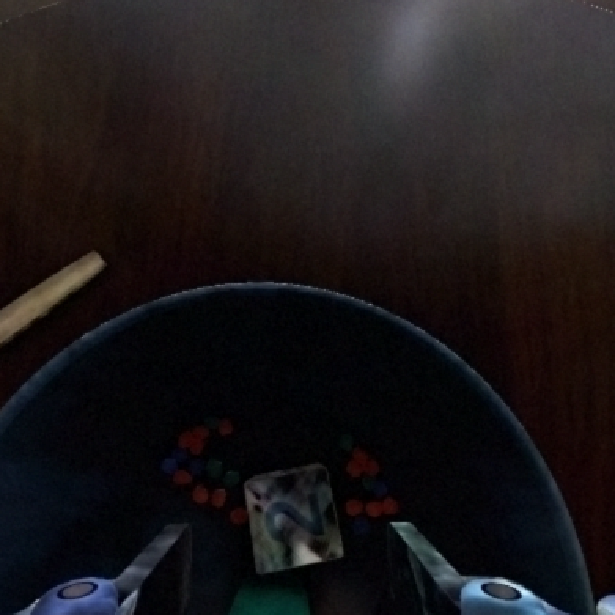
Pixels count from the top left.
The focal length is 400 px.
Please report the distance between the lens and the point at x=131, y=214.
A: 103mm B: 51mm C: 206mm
C: 206mm
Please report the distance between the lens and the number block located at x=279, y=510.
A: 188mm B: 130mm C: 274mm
B: 130mm
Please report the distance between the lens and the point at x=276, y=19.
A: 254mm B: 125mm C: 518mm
A: 254mm
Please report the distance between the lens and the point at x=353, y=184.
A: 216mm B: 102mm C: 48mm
A: 216mm
